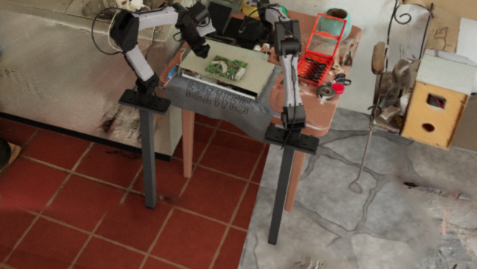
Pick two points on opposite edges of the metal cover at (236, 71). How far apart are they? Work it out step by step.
Physical size ~ 37.6 cm
Edge pixels: (186, 56), (267, 81)
Size in pixels = sqrt((267 - 186)**2 + (81 - 56)**2) = 85 px
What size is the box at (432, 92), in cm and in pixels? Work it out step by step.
Physical size ~ 43.0 cm
Edge pixels: (417, 141), (447, 50)
Size in pixels = sqrt((447 - 417)**2 + (141 - 50)**2) = 96 px
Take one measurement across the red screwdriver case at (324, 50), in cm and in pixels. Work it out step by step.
Physical size ~ 13.6 cm
Edge pixels: (307, 43), (334, 55)
Size in pixels = sqrt((334 - 307)**2 + (55 - 43)**2) = 30 px
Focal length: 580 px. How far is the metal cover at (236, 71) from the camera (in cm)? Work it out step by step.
Depth = focal length * physical size / size in pixels = 580 * 37.6 / 85 = 256.6 cm
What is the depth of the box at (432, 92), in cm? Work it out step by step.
Depth = focal length * physical size / size in pixels = 580 * 43.0 / 96 = 259.8 cm
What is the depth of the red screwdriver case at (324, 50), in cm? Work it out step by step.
Depth = focal length * physical size / size in pixels = 580 * 13.6 / 30 = 262.9 cm
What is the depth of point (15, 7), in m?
2.713
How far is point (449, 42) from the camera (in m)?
2.812
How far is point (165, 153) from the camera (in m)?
3.041
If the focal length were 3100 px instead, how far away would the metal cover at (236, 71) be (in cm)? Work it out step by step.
Depth = focal length * physical size / size in pixels = 3100 * 37.6 / 85 = 1371.3 cm
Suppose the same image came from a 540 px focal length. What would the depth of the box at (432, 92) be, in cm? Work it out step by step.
Depth = focal length * physical size / size in pixels = 540 * 43.0 / 96 = 241.9 cm
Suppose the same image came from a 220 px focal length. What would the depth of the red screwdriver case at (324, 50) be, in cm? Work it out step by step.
Depth = focal length * physical size / size in pixels = 220 * 13.6 / 30 = 99.7 cm
